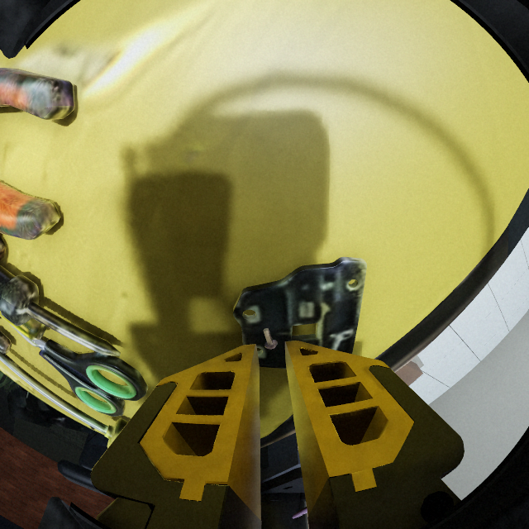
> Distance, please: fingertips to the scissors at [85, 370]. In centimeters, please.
It measures 10.5 cm.
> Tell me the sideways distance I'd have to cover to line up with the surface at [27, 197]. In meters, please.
0.092 m left, roughly.
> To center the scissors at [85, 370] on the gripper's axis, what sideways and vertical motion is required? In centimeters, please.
Move 10.0 cm left and 2.9 cm down.
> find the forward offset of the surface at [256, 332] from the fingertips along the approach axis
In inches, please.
Roughly 0.4 in ahead of the tips.
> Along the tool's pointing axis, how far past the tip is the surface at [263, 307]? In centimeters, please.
I'd say 0.9 cm.
